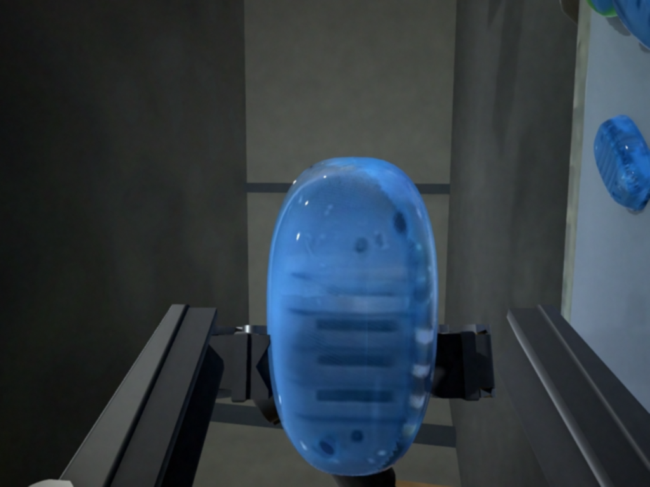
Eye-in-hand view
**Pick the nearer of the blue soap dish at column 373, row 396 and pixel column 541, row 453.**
pixel column 541, row 453

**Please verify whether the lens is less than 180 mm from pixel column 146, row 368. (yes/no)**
yes

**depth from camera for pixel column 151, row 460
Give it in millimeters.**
86 mm

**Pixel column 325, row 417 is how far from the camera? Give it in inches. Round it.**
6 in

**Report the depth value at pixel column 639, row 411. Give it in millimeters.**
94 mm

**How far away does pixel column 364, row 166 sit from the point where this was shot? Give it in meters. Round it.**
0.15 m

